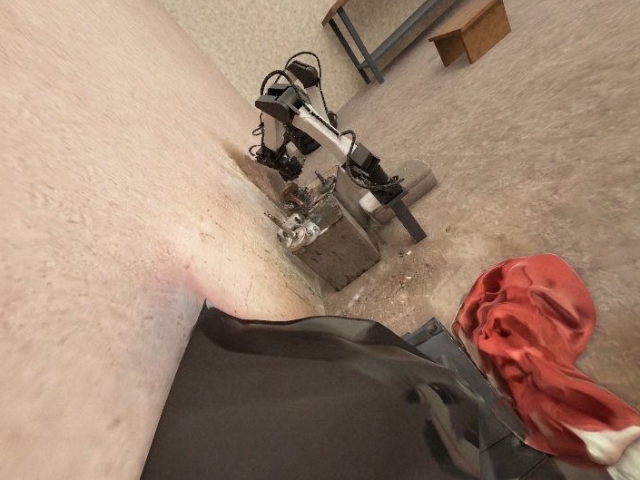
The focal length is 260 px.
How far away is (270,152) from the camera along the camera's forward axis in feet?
3.143

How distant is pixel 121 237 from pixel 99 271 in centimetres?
9.9

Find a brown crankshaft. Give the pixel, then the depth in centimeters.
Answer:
(289, 191), 105.8 centimeters

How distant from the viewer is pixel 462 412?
48.1cm

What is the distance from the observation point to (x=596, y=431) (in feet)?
1.298

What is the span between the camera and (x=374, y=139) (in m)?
1.889

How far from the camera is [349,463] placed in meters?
0.370

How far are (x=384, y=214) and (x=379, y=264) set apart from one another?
23.7cm

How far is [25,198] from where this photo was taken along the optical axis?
0.420m

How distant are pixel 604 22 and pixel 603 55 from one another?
0.276m

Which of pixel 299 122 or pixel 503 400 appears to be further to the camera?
pixel 299 122

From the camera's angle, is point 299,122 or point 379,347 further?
point 299,122

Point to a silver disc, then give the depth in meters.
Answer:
(300, 238), 0.887 meters

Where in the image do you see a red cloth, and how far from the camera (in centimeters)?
[526, 338], 49.7 centimeters

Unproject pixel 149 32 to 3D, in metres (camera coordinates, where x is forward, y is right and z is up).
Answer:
(1.642, -1.063, 1.302)

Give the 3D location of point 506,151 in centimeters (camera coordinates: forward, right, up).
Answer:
(93.9, 68.7, 32.8)

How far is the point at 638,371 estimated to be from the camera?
420 millimetres

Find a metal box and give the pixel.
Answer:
(329,255)

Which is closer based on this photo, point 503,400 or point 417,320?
point 503,400

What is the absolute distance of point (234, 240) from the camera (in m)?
0.849

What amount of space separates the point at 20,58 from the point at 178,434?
881 millimetres
